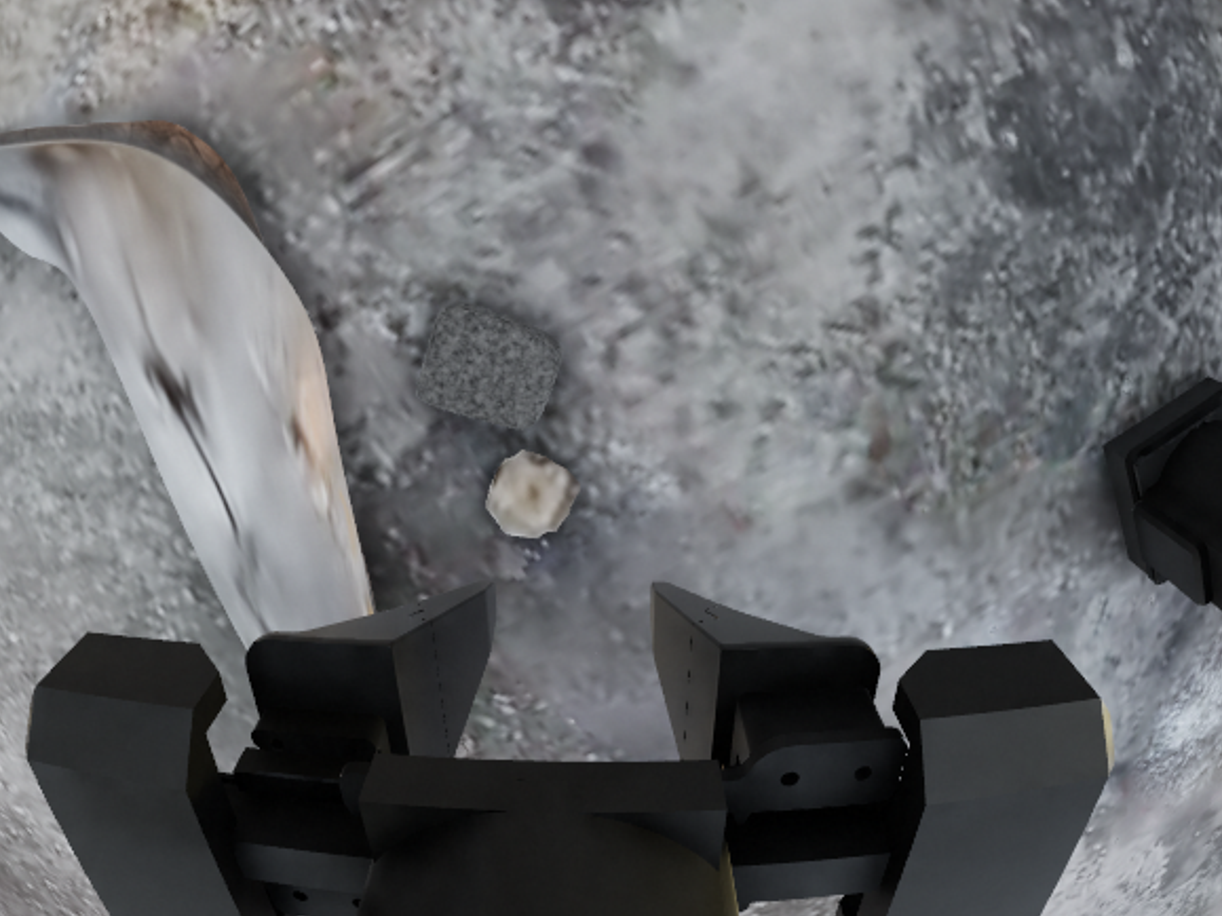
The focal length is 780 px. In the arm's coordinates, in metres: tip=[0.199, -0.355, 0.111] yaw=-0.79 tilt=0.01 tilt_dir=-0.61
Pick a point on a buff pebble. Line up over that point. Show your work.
Buff pebble: at (520, 488)
Where the gripper would land: (579, 489)
Error right in the picture ≈ -0.020 m
Error up in the picture ≈ 0.004 m
Picture right, in the arm's axes = (cos(yaw), sin(yaw)) = (cos(-0.79), sin(-0.79)) = (0.704, -0.710)
Picture up, in the arm's axes = (-sin(yaw), cos(yaw)) = (0.710, 0.704)
Move = error right * picture right + error up * picture up = -0.020 * (0.704, -0.710) + 0.004 * (0.710, 0.704) = (-0.011, 0.017) m
Target = tip + move = (0.199, -0.355) + (-0.011, 0.017) = (0.188, -0.338) m
Distance to move = sqrt((-0.011)^2 + 0.017^2) = 0.02025 m
Lined up to begin with (within 0.02 m)? 0.02025 >= 0.02, so no
